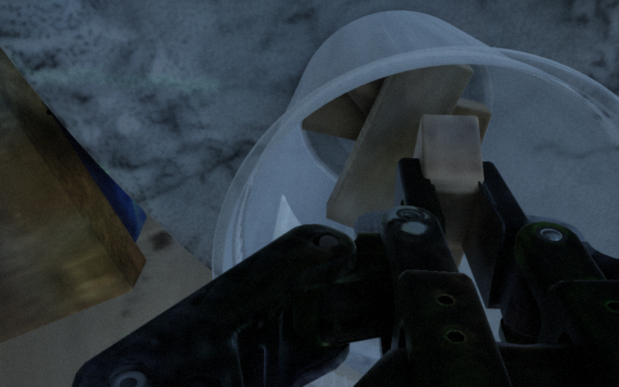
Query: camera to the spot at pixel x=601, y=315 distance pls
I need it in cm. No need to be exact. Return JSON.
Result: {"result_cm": 9}
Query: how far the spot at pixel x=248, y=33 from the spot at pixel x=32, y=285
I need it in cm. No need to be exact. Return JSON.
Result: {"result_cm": 20}
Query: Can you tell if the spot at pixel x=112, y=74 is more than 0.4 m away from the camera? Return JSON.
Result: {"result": false}
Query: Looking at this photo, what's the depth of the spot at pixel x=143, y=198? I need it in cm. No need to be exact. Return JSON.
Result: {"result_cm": 31}
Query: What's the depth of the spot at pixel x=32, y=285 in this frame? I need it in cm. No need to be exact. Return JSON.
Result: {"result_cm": 36}
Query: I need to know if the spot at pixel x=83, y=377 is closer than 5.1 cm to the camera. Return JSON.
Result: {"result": false}
